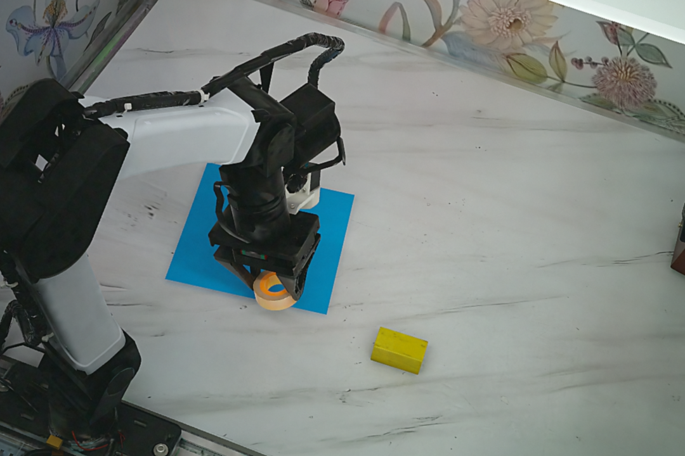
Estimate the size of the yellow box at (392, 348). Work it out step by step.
True size ≈ 5.8 cm
Endpoints: (374, 343), (423, 358)
Size in the image = sqrt((423 - 374)^2 + (358 - 343)^2) = 51 px
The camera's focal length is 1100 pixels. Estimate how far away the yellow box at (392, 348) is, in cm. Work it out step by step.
Distance = focal length * true size / size in the image = 1100 * 5.8 / 51 = 125.1 cm
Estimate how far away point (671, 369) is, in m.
1.313
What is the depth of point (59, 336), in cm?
98.1
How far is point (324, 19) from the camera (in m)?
1.680
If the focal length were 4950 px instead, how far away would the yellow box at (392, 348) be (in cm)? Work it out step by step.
Distance = focal length * true size / size in the image = 4950 * 5.8 / 51 = 562.9 cm
